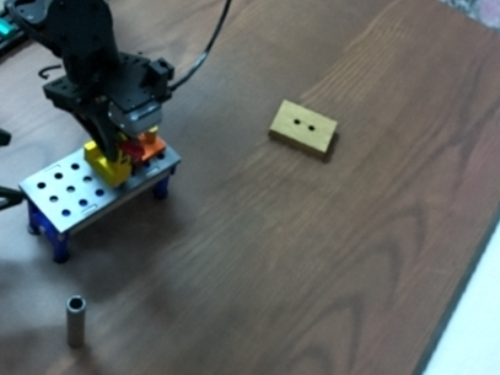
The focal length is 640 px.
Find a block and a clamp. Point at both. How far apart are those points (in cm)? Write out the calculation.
Block: at (300, 124), depth ≈ 98.9 cm
Clamp: at (100, 165), depth ≈ 74.9 cm
Offset in the image plane ≈ 27.6 cm
Depth offset = 98.9 − 74.9 = 24.0 cm
Straight-line distance = √(offset in the image plane² + depth offset²) = √(27.6² + 24.0²) = 36.6 cm
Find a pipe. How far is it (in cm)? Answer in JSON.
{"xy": [74, 321], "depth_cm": 68.2}
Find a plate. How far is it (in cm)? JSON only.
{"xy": [54, 192], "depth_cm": 75.6}
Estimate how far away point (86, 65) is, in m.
0.642
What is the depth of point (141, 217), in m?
0.864
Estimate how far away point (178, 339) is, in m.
0.774
